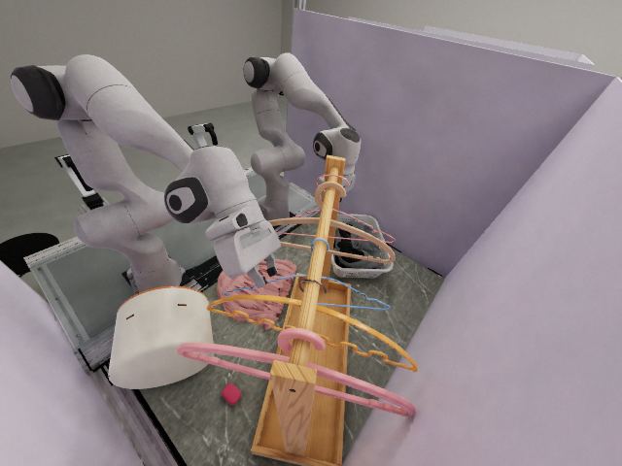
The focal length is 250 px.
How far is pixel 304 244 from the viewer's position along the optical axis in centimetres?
123.7

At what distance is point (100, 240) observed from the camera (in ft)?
2.226

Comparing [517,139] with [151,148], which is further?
[517,139]

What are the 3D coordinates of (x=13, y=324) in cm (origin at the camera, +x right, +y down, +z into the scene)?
(-62.7, 19.3, 52.9)

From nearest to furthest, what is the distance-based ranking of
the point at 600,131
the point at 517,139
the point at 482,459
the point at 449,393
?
the point at 482,459, the point at 449,393, the point at 600,131, the point at 517,139

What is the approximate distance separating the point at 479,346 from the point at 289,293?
749 millimetres

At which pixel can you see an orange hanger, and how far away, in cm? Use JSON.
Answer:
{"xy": [373, 331], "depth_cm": 43.6}

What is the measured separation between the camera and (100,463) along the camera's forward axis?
455 millimetres

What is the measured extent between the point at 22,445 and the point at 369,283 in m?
1.009

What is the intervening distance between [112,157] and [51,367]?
513 mm

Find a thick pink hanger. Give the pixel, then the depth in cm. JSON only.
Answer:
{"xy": [335, 377], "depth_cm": 38.1}

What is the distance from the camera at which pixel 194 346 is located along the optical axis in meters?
0.417

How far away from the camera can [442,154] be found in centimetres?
96.0

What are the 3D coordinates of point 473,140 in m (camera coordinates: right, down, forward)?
(0.566, -0.323, 0.874)

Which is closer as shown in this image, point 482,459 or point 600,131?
point 482,459

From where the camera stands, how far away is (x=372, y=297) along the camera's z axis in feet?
3.474

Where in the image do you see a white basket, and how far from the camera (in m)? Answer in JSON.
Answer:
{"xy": [348, 271], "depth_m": 1.020}

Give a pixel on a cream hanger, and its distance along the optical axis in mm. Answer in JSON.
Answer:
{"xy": [378, 242], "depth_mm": 682}

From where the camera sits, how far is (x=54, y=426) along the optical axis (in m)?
0.405

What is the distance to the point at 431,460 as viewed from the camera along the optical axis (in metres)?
0.279

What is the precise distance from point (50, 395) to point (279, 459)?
20.49 inches
